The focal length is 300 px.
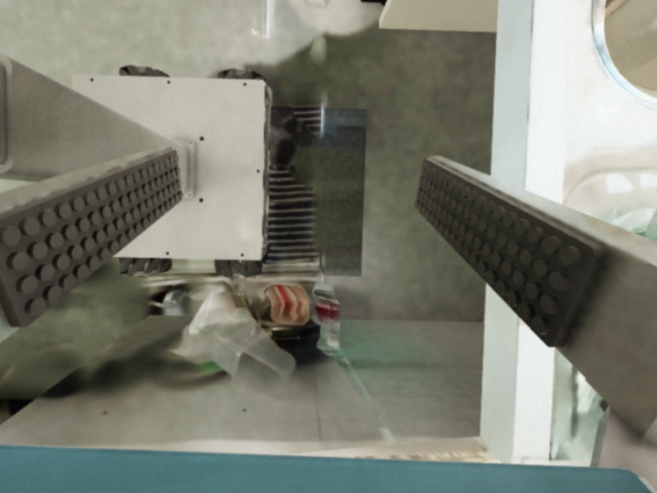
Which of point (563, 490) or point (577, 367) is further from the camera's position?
point (577, 367)

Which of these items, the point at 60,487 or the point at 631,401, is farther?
the point at 631,401

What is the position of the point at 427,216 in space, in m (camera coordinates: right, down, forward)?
(0.033, -0.013, 0.109)

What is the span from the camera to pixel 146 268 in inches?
40.27

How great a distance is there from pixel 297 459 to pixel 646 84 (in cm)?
66.6

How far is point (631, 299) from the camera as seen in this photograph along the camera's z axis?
47 millimetres

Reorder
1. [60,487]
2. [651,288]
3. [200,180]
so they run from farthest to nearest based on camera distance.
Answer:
[200,180]
[651,288]
[60,487]

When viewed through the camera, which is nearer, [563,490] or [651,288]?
[563,490]

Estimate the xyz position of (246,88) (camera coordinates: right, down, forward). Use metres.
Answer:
(-0.257, -0.493, 0.831)

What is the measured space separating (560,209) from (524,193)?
0.011m

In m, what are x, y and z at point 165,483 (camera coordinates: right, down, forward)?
(-0.009, 0.012, 0.017)

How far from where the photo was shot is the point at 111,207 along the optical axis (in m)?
0.069

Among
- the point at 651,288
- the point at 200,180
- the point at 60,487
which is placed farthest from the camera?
the point at 200,180

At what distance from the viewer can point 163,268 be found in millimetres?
1067

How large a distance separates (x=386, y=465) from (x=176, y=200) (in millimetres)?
111

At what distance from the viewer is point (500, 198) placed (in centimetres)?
7.1

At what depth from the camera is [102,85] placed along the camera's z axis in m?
0.783

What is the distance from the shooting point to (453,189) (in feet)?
0.299

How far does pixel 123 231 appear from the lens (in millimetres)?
76

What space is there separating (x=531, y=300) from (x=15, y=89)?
1.702ft

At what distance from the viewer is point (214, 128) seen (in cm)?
83.9

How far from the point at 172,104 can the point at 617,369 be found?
1034mm

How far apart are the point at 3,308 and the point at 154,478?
0.184ft
